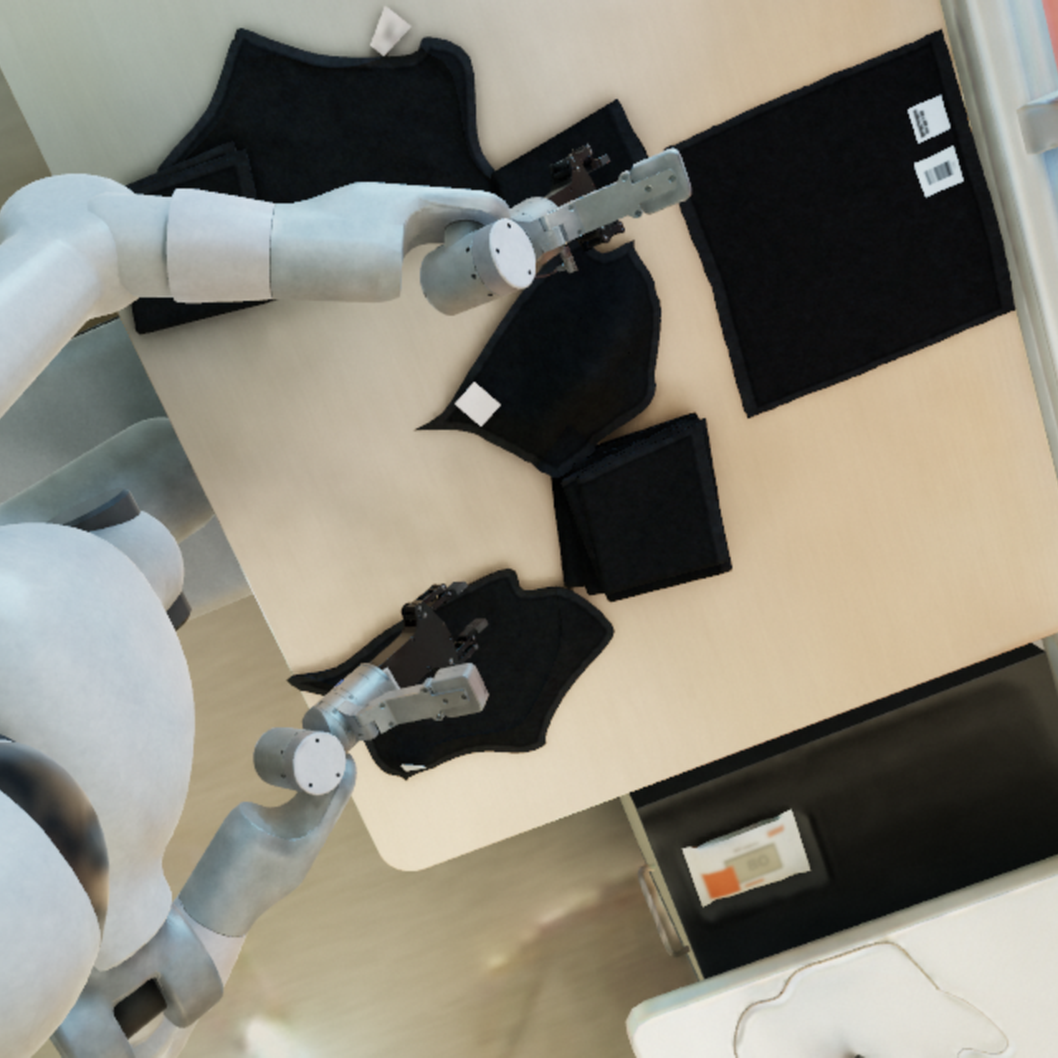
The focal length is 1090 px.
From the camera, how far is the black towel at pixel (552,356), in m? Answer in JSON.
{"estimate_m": 1.161}
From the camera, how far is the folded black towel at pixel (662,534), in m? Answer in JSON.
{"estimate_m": 1.207}
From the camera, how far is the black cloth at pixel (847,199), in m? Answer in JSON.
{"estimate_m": 1.160}
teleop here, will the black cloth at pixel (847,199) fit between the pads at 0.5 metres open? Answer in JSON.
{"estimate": true}
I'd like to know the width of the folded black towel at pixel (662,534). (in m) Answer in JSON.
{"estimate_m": 0.153}
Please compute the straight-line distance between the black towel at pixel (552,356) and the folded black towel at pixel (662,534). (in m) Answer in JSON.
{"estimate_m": 0.234}
